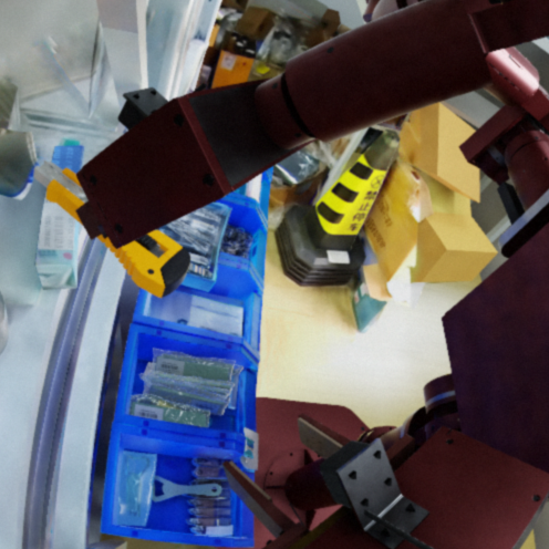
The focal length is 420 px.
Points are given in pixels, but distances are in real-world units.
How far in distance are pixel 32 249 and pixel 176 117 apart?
11.98 inches

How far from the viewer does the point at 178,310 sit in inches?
23.58

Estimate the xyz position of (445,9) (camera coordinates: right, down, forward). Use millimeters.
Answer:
(64, -107, 136)

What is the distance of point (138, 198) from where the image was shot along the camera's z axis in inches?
6.90

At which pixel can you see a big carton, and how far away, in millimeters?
[411, 206], 1460 millimeters

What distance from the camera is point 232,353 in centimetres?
52.7

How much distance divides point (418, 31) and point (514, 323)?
1.298ft

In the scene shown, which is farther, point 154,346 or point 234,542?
point 154,346

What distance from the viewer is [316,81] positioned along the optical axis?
0.169 meters

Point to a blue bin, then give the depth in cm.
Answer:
(137, 353), 53.5 cm

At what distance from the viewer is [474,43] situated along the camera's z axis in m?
0.135

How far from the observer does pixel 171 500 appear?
45.6 centimetres

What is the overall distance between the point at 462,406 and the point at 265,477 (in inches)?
31.39

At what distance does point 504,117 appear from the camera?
0.541m

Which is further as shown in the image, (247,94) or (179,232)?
(179,232)

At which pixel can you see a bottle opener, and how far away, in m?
(177, 489), 0.457 m

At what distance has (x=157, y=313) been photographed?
0.579 meters

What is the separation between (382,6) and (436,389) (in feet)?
1.723

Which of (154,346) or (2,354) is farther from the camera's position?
(154,346)

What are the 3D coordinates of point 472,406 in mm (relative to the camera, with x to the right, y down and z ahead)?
(243, 166, 470)
